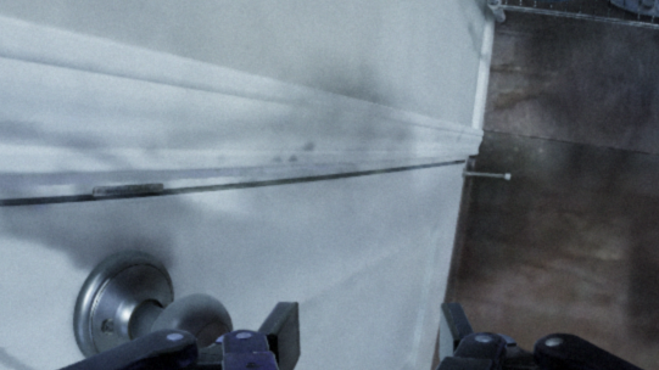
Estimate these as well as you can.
Say whether the point at column 111, row 307 is left of the gripper.
yes
For a student exercise: find the displacement, in the gripper frame, from the fingertips to the point at column 89, row 259.
134 mm left; 13 mm up; 28 mm forward
Before grasping the point at column 243, row 234, what lateral and vertical alignment move is needed?
91 mm left; 12 mm up
Compute the distance along the gripper's forward axis from the finger tips to the point at column 111, row 307.
31 mm
Please estimate how far the point at column 243, row 234 lies ahead of the gripper tips along its pointing axis.
148 mm
